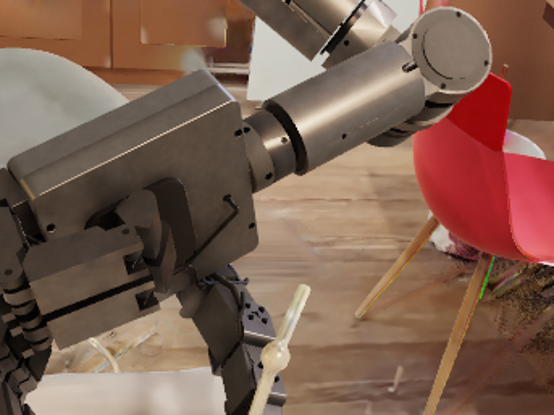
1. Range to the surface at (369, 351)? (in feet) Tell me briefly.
Somewhere near 6.5ft.
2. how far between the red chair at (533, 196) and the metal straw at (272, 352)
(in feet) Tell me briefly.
About 5.1ft.
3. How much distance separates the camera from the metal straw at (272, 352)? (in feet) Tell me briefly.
The camera is 1.3ft from the metal straw at (272, 352).
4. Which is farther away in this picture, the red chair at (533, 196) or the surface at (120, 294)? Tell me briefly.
The red chair at (533, 196) is the farther one.
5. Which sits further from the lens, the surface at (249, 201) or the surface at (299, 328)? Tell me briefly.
It's the surface at (299, 328).
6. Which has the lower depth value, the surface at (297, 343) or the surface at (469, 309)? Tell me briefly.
The surface at (469, 309) is closer.
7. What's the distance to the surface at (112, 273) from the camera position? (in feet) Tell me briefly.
Roughly 1.3ft from the viewpoint.
